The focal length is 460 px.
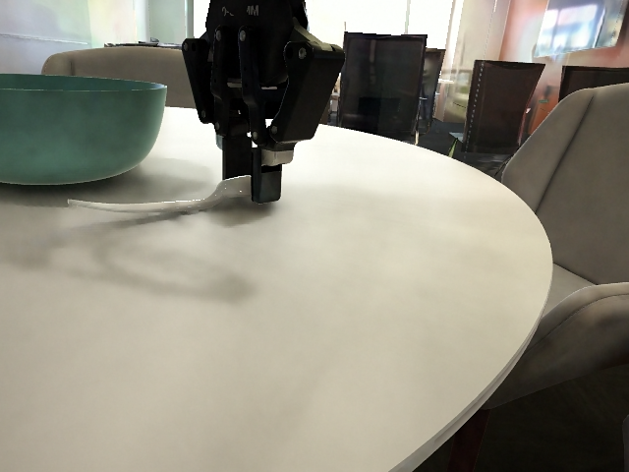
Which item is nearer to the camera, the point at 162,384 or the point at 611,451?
the point at 162,384

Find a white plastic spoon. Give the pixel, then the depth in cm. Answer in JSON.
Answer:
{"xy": [236, 188], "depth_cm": 30.0}

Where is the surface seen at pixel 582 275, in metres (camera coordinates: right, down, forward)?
(0.566, 0.084, 0.992)

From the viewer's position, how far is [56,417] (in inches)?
4.77

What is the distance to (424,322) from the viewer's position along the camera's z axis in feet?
0.60

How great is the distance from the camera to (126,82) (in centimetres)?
41.0

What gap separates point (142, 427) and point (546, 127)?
1.18 metres

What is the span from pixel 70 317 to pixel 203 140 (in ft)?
1.32

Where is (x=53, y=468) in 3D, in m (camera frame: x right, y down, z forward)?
(-0.062, 0.055, 0.106)

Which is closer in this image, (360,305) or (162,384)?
(162,384)

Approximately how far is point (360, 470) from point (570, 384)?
151.7 centimetres

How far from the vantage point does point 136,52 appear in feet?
3.90

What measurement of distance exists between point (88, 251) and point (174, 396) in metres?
0.12

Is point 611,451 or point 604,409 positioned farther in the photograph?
point 604,409

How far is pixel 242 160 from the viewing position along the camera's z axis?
0.33 metres

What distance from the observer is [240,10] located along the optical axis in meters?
0.27

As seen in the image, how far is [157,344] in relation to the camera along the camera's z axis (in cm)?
15.5

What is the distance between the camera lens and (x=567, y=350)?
0.58 metres
